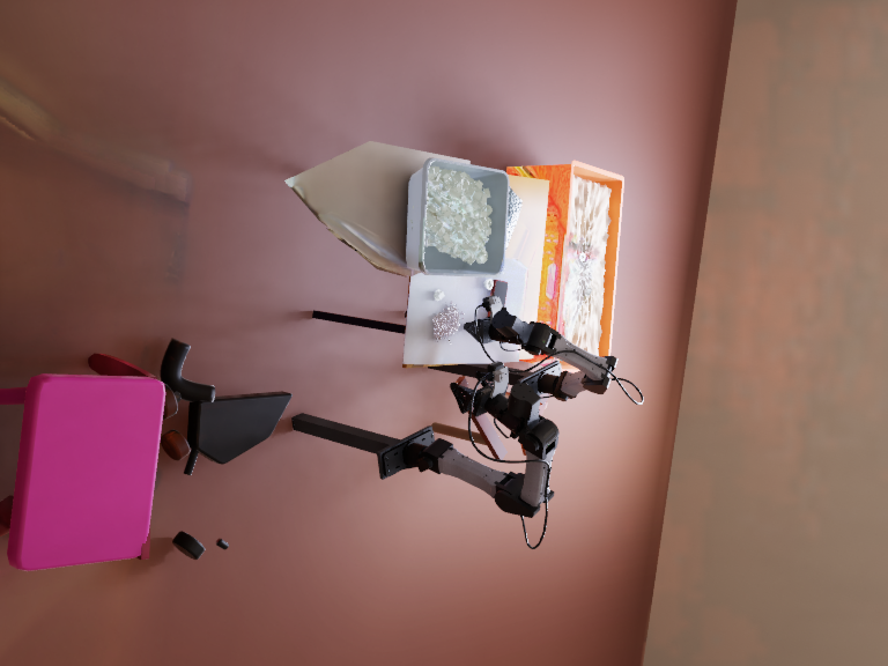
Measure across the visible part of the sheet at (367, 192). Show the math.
Real size ≈ 29.6 cm
Opposite edges: (344, 243), (390, 144)
Apparent size = √((390 - 344)² + (243 - 144)²) = 109 px
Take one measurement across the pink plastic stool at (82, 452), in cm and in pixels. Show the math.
Real size ≈ 39.7 cm
Opposite edges: (82, 374), (82, 563)
Apparent size = 563 - 374 = 189 px
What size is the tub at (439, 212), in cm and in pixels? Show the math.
Real size ≈ 30.0 cm
Opposite edges: (454, 276), (460, 163)
Apparent size = √((460 - 454)² + (276 - 163)²) = 113 px
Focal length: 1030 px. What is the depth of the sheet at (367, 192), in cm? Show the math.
Distance from the camera = focal length · real size / apparent size = 1030 · 29.6 / 109 = 279.7 cm
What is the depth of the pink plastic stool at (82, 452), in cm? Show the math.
Distance from the camera = focal length · real size / apparent size = 1030 · 39.7 / 189 = 216.4 cm
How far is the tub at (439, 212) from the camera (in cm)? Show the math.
Distance from the camera = focal length · real size / apparent size = 1030 · 30.0 / 113 = 273.5 cm
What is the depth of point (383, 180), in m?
2.69
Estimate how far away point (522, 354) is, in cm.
323.2
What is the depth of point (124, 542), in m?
2.21
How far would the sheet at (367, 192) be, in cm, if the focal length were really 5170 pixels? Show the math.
Distance from the camera = focal length · real size / apparent size = 5170 · 29.6 / 109 = 1404.0 cm
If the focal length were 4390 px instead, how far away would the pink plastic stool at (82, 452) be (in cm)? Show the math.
Distance from the camera = focal length · real size / apparent size = 4390 · 39.7 / 189 = 922.1 cm
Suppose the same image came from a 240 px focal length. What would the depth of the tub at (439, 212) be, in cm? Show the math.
Distance from the camera = focal length · real size / apparent size = 240 · 30.0 / 113 = 63.7 cm
